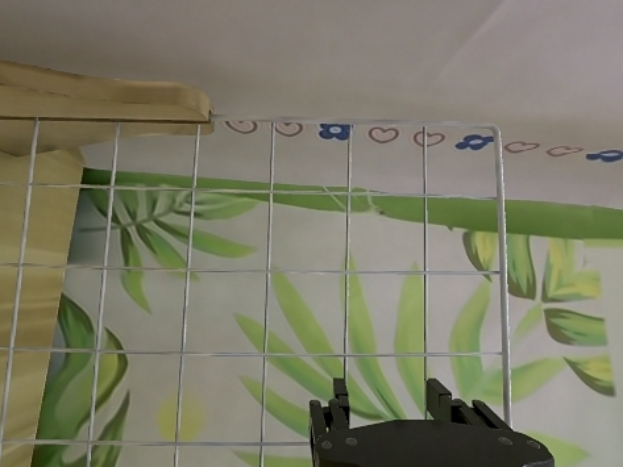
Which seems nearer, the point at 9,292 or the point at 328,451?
the point at 328,451

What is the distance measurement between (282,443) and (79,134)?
0.797ft

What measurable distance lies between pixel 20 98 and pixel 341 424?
0.237m

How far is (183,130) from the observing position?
198mm

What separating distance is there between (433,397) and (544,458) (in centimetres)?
6.5

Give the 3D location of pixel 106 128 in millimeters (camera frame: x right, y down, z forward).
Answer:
(-135, -70, 197)

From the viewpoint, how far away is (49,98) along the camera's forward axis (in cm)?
16.3

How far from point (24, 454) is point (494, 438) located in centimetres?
38.3

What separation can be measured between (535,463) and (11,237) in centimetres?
37.5

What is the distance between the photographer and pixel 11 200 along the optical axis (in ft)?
0.835

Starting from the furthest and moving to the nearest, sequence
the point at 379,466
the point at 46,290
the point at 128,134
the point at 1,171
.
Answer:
the point at 46,290
the point at 1,171
the point at 128,134
the point at 379,466

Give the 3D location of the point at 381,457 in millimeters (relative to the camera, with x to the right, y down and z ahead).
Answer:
(25, 79, 101)

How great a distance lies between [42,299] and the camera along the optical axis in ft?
0.935

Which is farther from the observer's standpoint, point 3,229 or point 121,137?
point 3,229

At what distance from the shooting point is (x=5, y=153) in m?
0.248

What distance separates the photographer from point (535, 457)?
100 millimetres

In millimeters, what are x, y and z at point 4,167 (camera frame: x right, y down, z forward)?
(-251, -54, 249)

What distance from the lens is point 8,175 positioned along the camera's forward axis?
25.2cm

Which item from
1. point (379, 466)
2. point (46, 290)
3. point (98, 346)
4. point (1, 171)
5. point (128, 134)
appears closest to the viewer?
point (379, 466)

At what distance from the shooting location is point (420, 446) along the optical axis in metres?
0.107

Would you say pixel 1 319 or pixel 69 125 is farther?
pixel 1 319

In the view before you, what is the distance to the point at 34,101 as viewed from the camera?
0.549 ft
